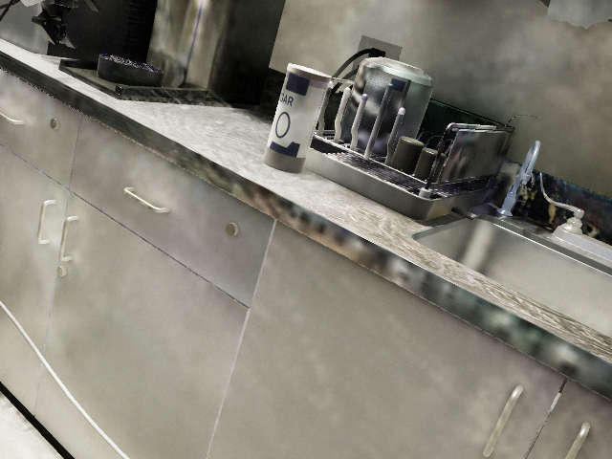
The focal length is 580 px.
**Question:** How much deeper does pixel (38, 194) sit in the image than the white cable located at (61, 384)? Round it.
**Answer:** About 52 cm

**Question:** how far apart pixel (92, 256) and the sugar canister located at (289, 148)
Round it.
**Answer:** About 49 cm

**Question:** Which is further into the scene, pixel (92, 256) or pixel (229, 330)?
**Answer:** Pixel (92, 256)

